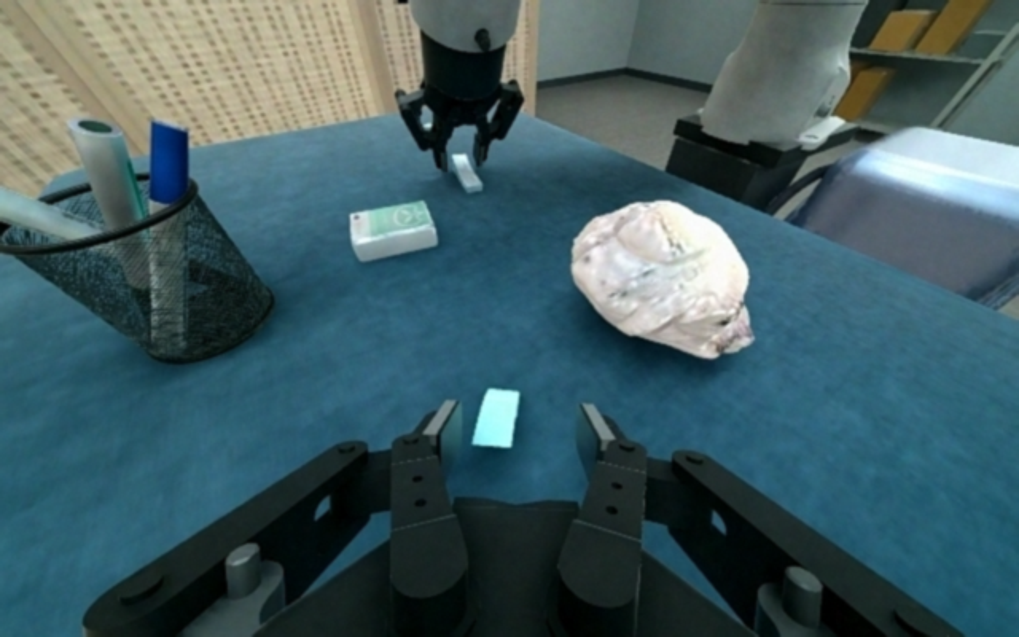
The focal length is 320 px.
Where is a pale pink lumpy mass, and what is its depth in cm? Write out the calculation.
Pixel: (694, 287)
Edge pixels: (648, 339), (688, 208)
Apparent span = sqrt((688 - 648)^2 + (339 - 208)^2) = 137 px
Actual span ≈ 7.7 cm
Distance = focal length * actual span / apparent span = 320 * 7.7 / 137 = 18.0 cm
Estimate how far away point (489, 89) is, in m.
0.295
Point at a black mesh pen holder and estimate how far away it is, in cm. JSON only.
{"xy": [34, 255], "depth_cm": 14.9}
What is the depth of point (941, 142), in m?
0.404
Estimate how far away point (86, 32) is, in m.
0.537
